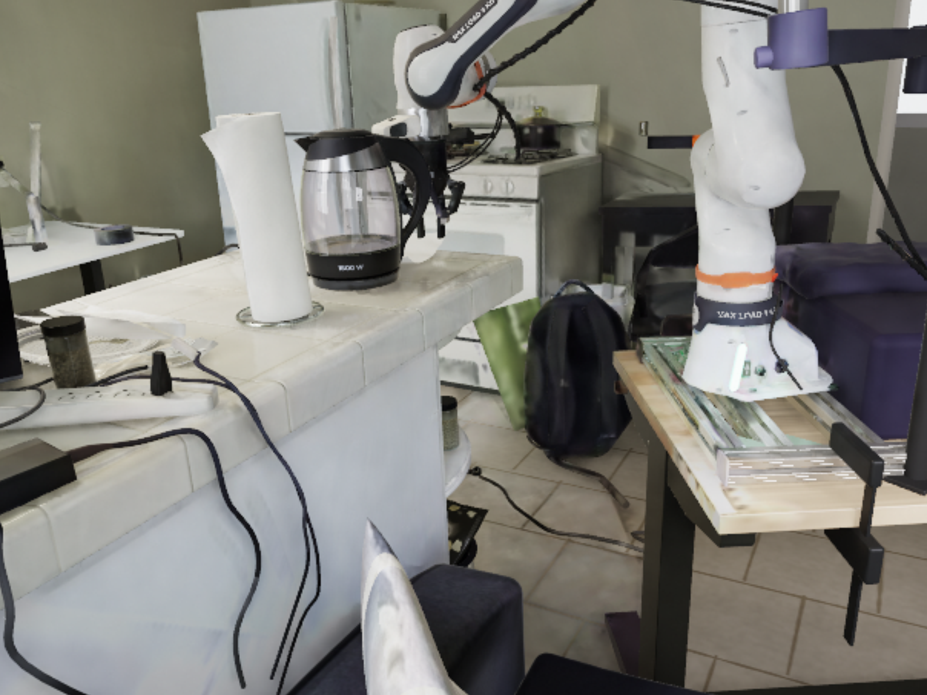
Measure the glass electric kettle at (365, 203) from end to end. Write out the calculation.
Actual size ≈ 23.2 cm
Opposite edges: (359, 128), (372, 279)
Size in pixels = √((372 - 359)² + (279 - 128)²) = 152 px
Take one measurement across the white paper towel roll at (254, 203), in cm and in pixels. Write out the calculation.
Actual size ≈ 28.2 cm
Opposite edges: (239, 113), (274, 321)
Size in pixels = √((274 - 239)² + (321 - 113)²) = 211 px
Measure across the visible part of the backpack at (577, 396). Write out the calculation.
Actual size ≈ 62.6 cm
Opposite edges: (577, 279), (577, 474)
Size in pixels = 474 - 279 = 195 px
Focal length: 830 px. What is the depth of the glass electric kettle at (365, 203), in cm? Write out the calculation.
Distance = focal length · actual size / size in pixels = 830 · 23.2 / 152 = 126.7 cm
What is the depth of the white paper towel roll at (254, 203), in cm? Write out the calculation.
Distance = focal length · actual size / size in pixels = 830 · 28.2 / 211 = 110.9 cm
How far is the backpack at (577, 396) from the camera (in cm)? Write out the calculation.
Distance = focal length · actual size / size in pixels = 830 · 62.6 / 195 = 266.5 cm
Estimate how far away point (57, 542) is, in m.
0.697
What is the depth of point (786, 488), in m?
1.078
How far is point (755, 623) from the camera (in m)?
1.937
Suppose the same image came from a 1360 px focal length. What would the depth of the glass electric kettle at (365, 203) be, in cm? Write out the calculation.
Distance = focal length · actual size / size in pixels = 1360 · 23.2 / 152 = 207.6 cm
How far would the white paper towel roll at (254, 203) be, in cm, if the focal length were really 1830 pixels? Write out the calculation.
Distance = focal length · actual size / size in pixels = 1830 · 28.2 / 211 = 244.6 cm
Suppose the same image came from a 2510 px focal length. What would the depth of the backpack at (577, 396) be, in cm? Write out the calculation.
Distance = focal length · actual size / size in pixels = 2510 · 62.6 / 195 = 805.8 cm
